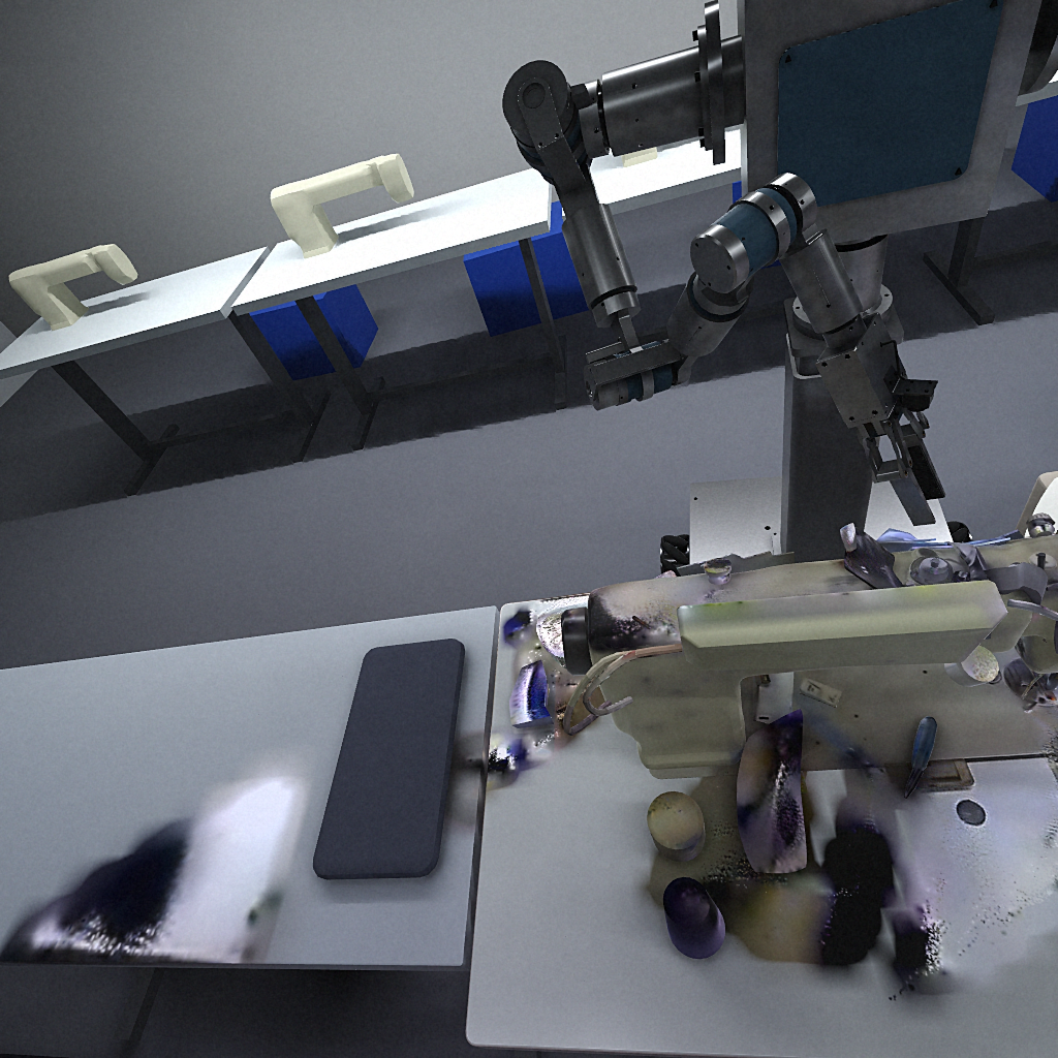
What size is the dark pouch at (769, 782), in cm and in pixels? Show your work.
True span ≈ 15.8 cm
Edges: (768, 724), (773, 872)
Apparent span = √((773 - 768)² + (872 - 724)²) = 148 px
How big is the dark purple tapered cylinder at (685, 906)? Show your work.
True span ≈ 8.2 cm
Edges: (672, 880), (710, 956)
Apparent span = √((710 - 672)² + (956 - 880)²) = 85 px
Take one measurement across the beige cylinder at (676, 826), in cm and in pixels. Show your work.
True span ≈ 5.9 cm
Edges: (651, 835), (703, 817)
Apparent span = √((703 - 651)² + (835 - 817)²) = 55 px
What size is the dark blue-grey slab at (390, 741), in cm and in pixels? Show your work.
True span ≈ 32.3 cm
Edges: (373, 878), (403, 643)
Apparent span = √((403 - 373)² + (878 - 643)²) = 237 px
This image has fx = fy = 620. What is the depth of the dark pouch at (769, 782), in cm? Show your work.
Distance from the camera = focal length × true span / apparent span = 620 × 15.8 / 148 = 66.2 cm
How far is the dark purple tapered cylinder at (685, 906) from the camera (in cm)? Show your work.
Distance from the camera = focal length × true span / apparent span = 620 × 8.2 / 85 = 59.8 cm
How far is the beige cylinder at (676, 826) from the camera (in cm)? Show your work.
Distance from the camera = focal length × true span / apparent span = 620 × 5.9 / 55 = 66.5 cm
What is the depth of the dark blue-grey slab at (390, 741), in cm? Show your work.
Distance from the camera = focal length × true span / apparent span = 620 × 32.3 / 237 = 84.5 cm
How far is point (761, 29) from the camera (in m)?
0.643
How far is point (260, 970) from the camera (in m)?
1.438
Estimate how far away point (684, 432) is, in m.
2.264
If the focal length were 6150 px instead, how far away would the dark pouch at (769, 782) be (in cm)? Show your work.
Distance from the camera = focal length × true span / apparent span = 6150 × 15.8 / 148 = 656.6 cm
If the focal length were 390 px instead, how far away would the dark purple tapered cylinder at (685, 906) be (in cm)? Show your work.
Distance from the camera = focal length × true span / apparent span = 390 × 8.2 / 85 = 37.6 cm
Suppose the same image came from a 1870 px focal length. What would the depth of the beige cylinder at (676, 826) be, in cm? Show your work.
Distance from the camera = focal length × true span / apparent span = 1870 × 5.9 / 55 = 200.6 cm
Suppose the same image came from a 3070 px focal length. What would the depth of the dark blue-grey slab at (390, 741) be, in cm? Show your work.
Distance from the camera = focal length × true span / apparent span = 3070 × 32.3 / 237 = 418.4 cm
